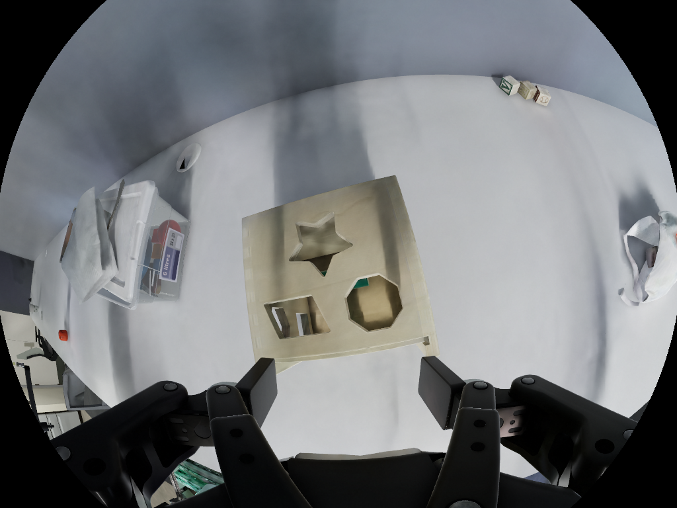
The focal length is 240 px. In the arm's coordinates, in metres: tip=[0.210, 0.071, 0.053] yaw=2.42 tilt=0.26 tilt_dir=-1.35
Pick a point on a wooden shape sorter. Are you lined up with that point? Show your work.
Wooden shape sorter: at (373, 239)
Spot straight below the gripper: (367, 343)
Gap right in the picture ≈ 0.012 m
Gap up in the picture ≈ 0.085 m
Picture right, in the arm's axes = (cos(yaw), sin(yaw)) = (cos(2.42), sin(2.42)) = (-0.751, 0.661)
Picture up, in the arm's axes = (-sin(yaw), cos(yaw)) = (-0.661, -0.751)
Move = gap right × picture right + gap up × picture up = 0.012 × (-0.751, 0.661) + 0.085 × (-0.661, -0.751) = (-0.065, -0.056) m
New position = tip + move = (0.210, 0.071) + (-0.065, -0.056) = (0.145, 0.015) m
Length of the move = √((-0.065)² + (-0.056)²) = 0.086 m
Lined up (within 0.02 m)? 0.086 ≥ 0.02, so no
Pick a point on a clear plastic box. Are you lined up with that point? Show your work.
Clear plastic box: at (165, 266)
Spot straight below the gripper: (367, 343)
Gap right in the picture ≈ -0.341 m
Gap up in the picture ≈ 0.089 m
Picture right, in the arm's axes = (cos(yaw), sin(yaw)) = (cos(2.42), sin(2.42)) = (-0.751, 0.661)
Picture up, in the arm's axes = (-sin(yaw), cos(yaw)) = (-0.661, -0.751)
Move = gap right × picture right + gap up × picture up = -0.341 × (-0.751, 0.661) + 0.089 × (-0.661, -0.751) = (0.197, -0.292) m
New position = tip + move = (0.210, 0.071) + (0.197, -0.292) = (0.407, -0.221) m
Length of the move = √(0.197² + (-0.292)²) = 0.352 m
Lined up (within 0.02 m)? 0.352 ≥ 0.02, so no
